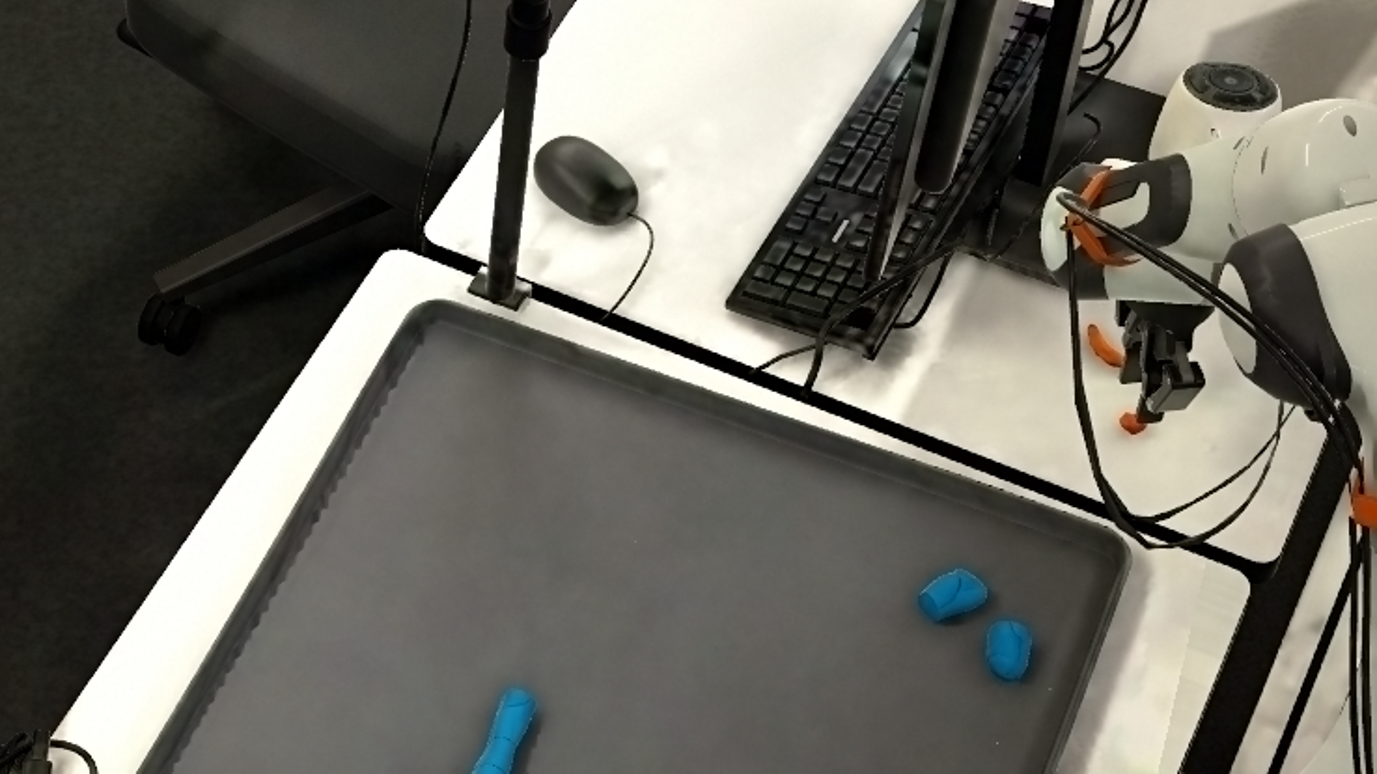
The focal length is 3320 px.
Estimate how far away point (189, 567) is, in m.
2.59
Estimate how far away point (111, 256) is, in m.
3.75
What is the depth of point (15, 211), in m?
3.79
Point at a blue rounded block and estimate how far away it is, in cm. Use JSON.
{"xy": [952, 590], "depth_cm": 256.0}
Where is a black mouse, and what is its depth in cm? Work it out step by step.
Pixel: (584, 176)
Edges: (565, 212), (606, 151)
Size in pixels = sqrt((606 - 565)^2 + (212 - 151)^2) = 73 px
Actual size: about 6.4 cm
Depth = focal length * actual size / size in pixels = 3320 * 6.4 / 73 = 291.1 cm
